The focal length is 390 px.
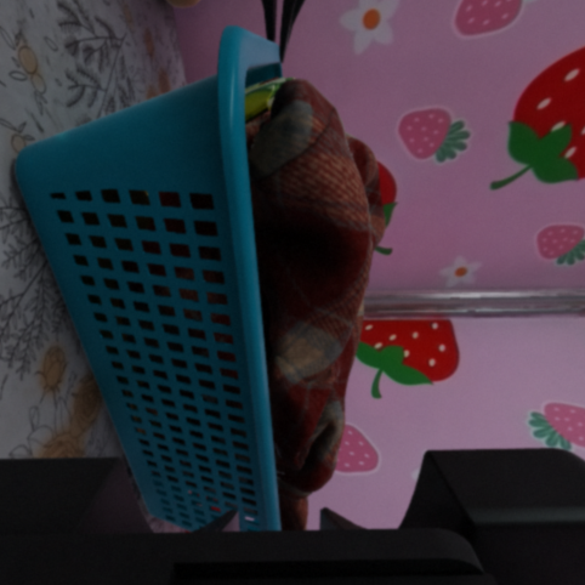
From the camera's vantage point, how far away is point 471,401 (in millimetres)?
547

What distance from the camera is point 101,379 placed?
217mm

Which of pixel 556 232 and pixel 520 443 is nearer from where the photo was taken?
pixel 520 443

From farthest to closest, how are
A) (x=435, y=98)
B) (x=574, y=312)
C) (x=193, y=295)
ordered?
(x=574, y=312) → (x=435, y=98) → (x=193, y=295)

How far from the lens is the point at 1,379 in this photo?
156 mm

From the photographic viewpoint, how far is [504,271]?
2.114 ft

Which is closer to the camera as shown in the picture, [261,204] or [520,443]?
[261,204]

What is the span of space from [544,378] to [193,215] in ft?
1.98

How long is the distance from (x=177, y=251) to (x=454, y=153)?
45.4cm

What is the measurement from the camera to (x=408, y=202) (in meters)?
0.57

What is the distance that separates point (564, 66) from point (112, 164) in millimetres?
540

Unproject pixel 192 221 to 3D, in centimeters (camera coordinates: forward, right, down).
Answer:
(14.5, -3.9, -2.7)

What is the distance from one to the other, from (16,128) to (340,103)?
40.4cm

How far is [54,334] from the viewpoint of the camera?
189 mm

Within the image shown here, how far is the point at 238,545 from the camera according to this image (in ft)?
0.12

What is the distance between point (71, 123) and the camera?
204 millimetres

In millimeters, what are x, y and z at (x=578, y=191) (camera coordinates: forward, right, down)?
(554, 396, -143)
